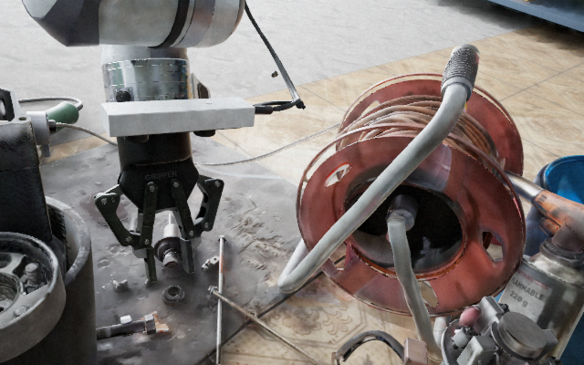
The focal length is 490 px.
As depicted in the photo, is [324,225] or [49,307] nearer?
[49,307]

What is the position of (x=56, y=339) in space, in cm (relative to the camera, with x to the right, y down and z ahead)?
(-17.0, 11.3, 35.0)

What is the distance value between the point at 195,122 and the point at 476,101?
32.0cm

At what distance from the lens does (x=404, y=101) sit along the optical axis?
1.865 ft

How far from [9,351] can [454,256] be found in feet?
1.269

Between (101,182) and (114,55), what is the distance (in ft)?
0.888

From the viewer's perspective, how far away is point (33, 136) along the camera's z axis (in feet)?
1.020

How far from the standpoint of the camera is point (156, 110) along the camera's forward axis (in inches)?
16.43

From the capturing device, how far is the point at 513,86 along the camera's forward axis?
1354 mm

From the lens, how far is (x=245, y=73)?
3.675ft

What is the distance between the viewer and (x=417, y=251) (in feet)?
1.786

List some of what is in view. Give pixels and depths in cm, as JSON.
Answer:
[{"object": "red cable reel", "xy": [443, 225], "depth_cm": 51.6}, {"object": "round dark bushing", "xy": [168, 290], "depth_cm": 53.6}]

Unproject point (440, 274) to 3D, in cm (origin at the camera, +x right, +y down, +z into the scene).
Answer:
(15.4, 9.6, 50.5)

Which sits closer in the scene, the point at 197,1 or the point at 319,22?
the point at 197,1

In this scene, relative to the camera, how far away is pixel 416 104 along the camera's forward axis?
55.9 cm

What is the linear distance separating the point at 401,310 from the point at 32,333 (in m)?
0.384

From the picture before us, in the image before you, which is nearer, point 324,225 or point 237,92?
point 324,225

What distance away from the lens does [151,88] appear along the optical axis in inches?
18.36
